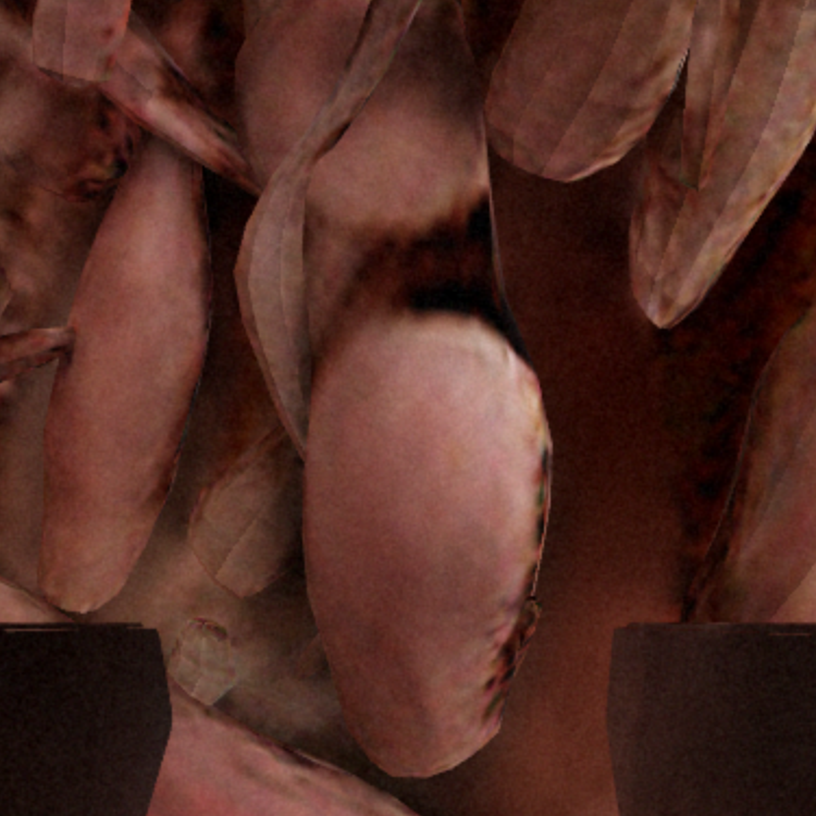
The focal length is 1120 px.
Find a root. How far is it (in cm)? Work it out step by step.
Position in the image: (421, 590)
Edges: (311, 376), (537, 376)
Span in the image = 537 − 311 = 226 px
Real span ≈ 2.2 cm
Distance from the camera = focal length × real span ÷ span in the image = 1120 × 2.2 ÷ 226 = 10.9 cm
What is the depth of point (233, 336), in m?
0.12
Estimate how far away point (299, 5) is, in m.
0.10
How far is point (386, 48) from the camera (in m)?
0.09
